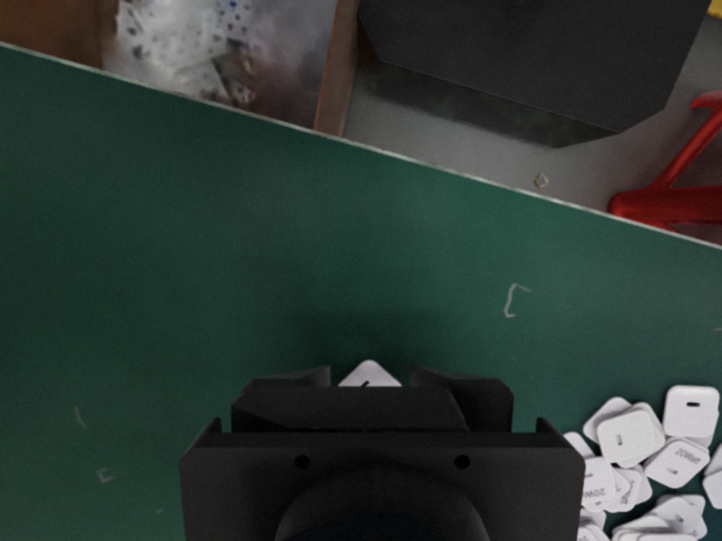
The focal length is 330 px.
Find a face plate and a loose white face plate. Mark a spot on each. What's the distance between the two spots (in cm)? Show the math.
Face plate: at (667, 510), depth: about 20.8 cm
Loose white face plate: at (678, 410), depth: about 19.4 cm
Offset in the image plane: about 7.0 cm
Depth offset = 20.8 - 19.4 = 1.4 cm
Distance = sqrt(offset in the image plane^2 + depth offset^2) = sqrt(7.0^2 + 1.4^2) = 7.1 cm
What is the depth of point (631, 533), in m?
0.21
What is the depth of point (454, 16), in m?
0.59
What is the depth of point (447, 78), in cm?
61.0
